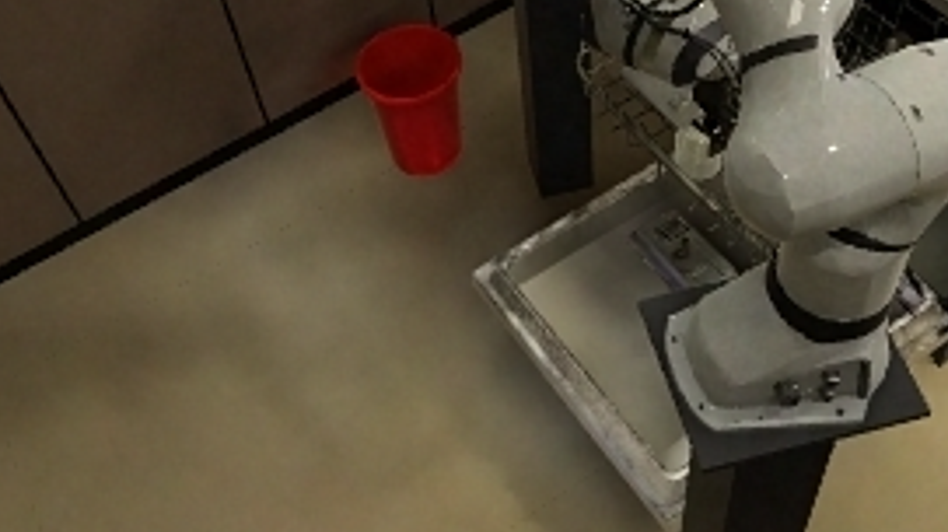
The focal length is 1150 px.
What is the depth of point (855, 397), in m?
1.135
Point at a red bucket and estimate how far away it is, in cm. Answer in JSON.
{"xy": [425, 85], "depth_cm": 251.5}
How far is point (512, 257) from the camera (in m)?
2.088
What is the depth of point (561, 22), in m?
2.035
